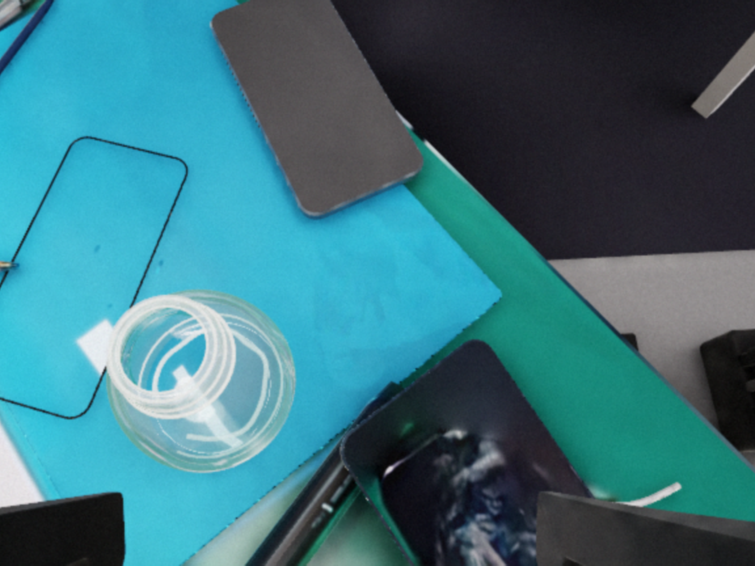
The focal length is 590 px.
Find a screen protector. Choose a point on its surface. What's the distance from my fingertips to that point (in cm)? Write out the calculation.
Where the fingertips would meet: pixel (330, 523), depth: about 11.8 cm
Screen protector: pixel (55, 278), depth: about 30.7 cm
Forward = object depth - fingertip depth = 30.7 - 11.8 = 18.9 cm
Right of the fingertips: about -15.1 cm
Down from the fingertips: about -5.1 cm
Distance = sqrt(forward^2 + right^2 + down^2) = sqrt(18.9^2 + (-15.1)^2 + (-5.1)^2) = 24.7 cm
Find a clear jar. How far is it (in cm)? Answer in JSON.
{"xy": [173, 391], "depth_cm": 20.5}
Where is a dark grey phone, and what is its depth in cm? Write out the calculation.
Pixel: (320, 150)
Edge pixels: (258, 124), (370, 68)
Span in the image = sqrt((370 - 258)^2 + (124 - 68)^2) = 125 px
Physical span: about 7.3 cm
Distance from the camera = focal length * physical span / span in the image = 590 * 7.3 / 125 = 34.5 cm
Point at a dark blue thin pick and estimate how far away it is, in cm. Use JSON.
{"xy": [19, 43], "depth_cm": 35.5}
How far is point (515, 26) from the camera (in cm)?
134.6
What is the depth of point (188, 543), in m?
0.27
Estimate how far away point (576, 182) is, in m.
1.21
